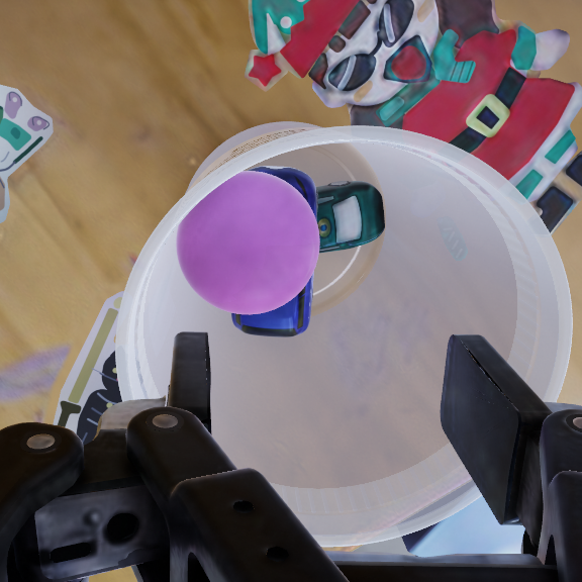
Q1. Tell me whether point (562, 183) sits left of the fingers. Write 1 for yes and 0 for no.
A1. 0

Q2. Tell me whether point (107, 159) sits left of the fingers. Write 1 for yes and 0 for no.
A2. 1

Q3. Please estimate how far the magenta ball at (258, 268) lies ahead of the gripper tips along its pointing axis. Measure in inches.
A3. 3.1in

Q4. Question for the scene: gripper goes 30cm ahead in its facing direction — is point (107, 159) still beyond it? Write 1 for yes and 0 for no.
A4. 0

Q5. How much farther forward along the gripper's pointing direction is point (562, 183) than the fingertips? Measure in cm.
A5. 16.8cm

